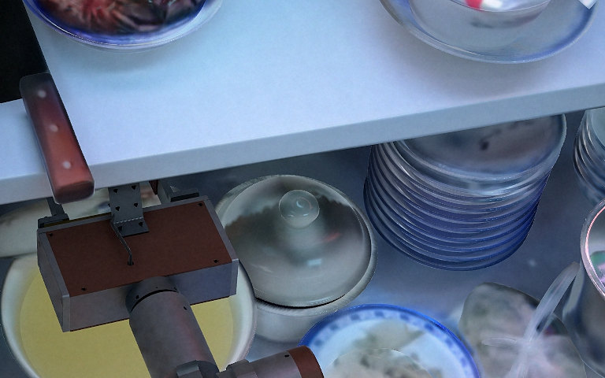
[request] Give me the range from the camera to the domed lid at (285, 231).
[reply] 1.66 meters
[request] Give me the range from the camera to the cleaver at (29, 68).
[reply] 1.52 meters
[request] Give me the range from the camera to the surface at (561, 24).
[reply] 1.62 meters
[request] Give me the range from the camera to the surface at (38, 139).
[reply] 1.46 meters
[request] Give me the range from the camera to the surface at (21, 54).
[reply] 1.53 meters
